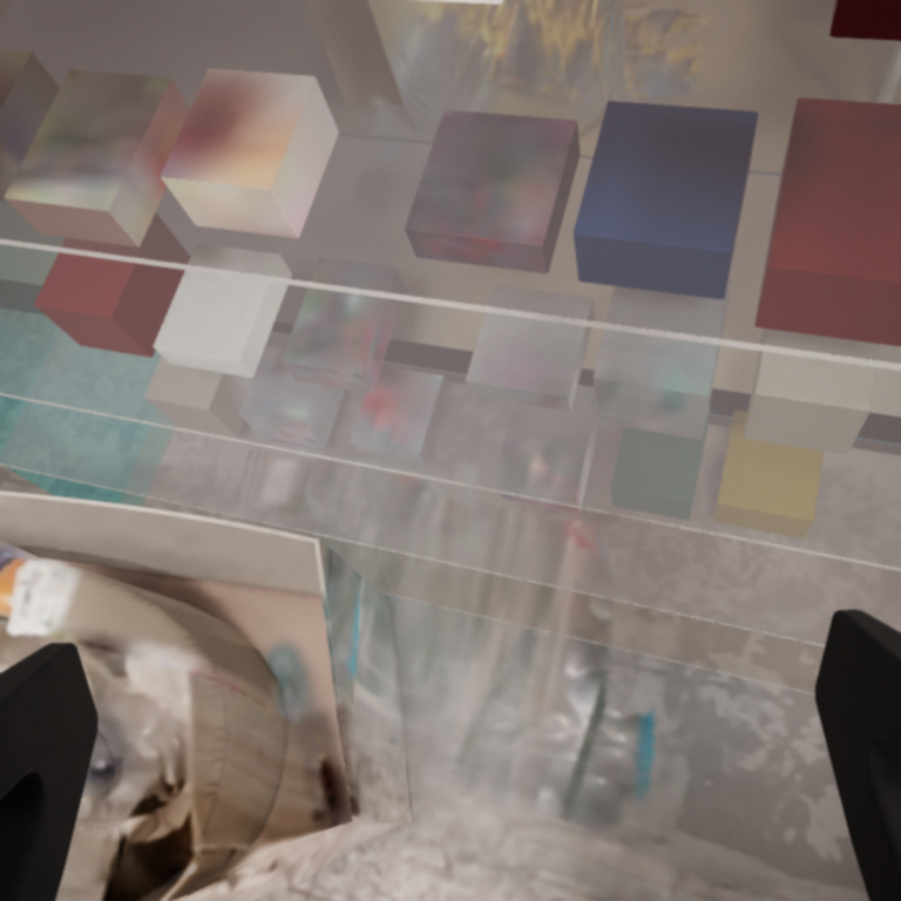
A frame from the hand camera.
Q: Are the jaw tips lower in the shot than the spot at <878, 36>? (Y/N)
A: Y.
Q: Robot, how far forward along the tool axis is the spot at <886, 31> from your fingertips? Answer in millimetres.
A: About 366 millimetres.
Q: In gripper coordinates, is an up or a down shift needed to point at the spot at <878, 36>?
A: Go up.
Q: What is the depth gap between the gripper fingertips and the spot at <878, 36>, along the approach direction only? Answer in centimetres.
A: It's 36.9 centimetres.
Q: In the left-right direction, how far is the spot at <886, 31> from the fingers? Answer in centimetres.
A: Around 19.1 centimetres right.
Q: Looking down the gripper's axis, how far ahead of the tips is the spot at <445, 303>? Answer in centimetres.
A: Roughly 29.9 centimetres ahead of the tips.
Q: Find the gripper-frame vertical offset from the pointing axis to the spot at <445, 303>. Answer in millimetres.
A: Go 73 millimetres down.
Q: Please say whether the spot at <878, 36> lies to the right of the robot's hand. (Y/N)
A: Y
